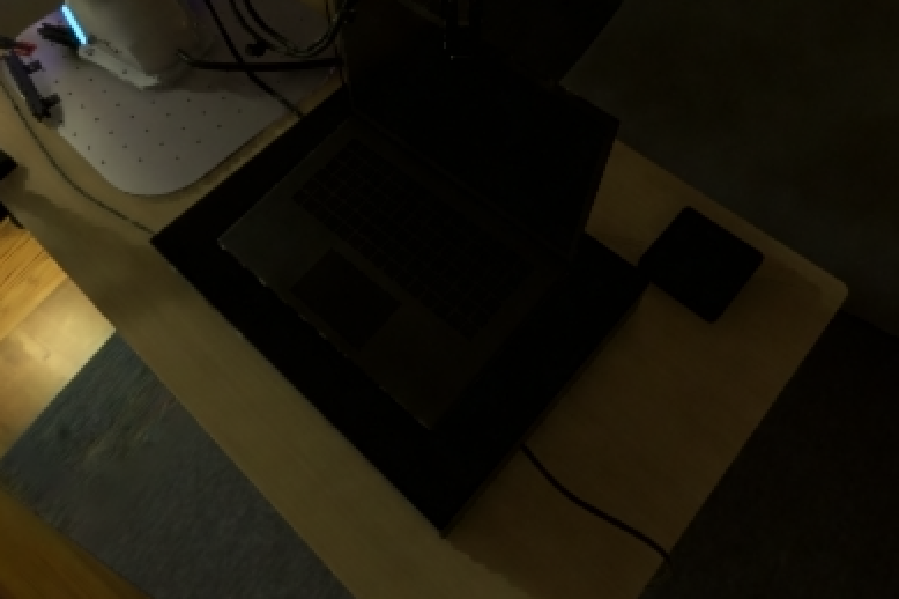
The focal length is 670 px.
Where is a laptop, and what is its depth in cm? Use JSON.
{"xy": [431, 257], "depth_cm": 74.9}
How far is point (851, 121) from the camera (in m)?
1.50
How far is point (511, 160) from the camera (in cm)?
67.2
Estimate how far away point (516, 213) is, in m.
0.73
